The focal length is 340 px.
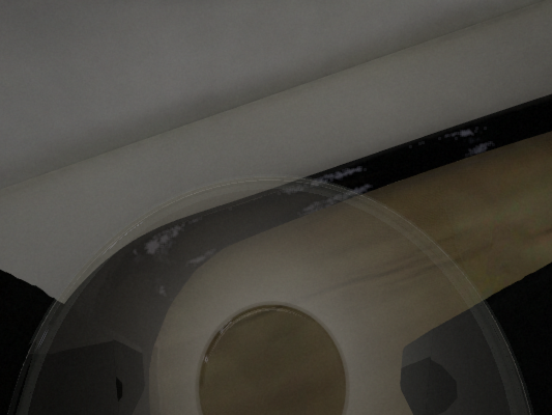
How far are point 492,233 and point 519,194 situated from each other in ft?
0.11

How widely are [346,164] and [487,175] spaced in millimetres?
93

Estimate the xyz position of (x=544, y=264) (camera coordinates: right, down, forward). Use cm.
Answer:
(14.9, 3.1, 19.1)

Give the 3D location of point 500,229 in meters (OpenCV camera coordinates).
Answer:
(0.130, 0.013, 0.200)

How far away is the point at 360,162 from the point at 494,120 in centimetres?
9.2

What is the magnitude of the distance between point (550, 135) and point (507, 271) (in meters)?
0.11

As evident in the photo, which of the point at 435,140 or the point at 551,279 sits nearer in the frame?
the point at 551,279

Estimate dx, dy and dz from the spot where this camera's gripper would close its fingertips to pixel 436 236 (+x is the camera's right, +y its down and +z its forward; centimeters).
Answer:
(9.3, -1.7, 11.1)

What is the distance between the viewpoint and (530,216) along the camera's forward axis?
0.20 m

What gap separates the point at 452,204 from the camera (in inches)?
8.12

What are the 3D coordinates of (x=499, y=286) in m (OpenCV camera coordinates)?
(0.121, 0.043, 0.186)

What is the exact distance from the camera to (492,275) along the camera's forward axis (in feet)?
0.62

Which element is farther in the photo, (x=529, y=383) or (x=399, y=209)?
(x=399, y=209)

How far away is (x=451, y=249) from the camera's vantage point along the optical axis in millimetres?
195

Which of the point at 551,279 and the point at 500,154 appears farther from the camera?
the point at 500,154

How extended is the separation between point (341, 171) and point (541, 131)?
0.473 feet

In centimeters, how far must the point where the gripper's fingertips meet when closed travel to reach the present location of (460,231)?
15.7

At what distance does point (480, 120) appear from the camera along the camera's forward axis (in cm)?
21.2

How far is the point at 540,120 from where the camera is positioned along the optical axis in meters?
0.22

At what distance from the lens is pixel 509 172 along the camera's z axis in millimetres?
216

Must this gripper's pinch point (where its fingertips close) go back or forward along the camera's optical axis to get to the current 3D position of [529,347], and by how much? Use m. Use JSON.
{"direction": "back", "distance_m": 0.040}

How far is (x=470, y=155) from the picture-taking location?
0.729ft

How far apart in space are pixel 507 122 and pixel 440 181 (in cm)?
5.8

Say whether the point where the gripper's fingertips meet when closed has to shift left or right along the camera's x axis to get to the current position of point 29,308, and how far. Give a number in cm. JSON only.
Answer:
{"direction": "left", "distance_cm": 3.4}

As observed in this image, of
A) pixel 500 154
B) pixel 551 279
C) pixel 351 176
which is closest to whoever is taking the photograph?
pixel 551 279

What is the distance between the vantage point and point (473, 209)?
20.5 centimetres

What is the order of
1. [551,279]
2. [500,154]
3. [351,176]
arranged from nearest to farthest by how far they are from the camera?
[551,279] → [351,176] → [500,154]
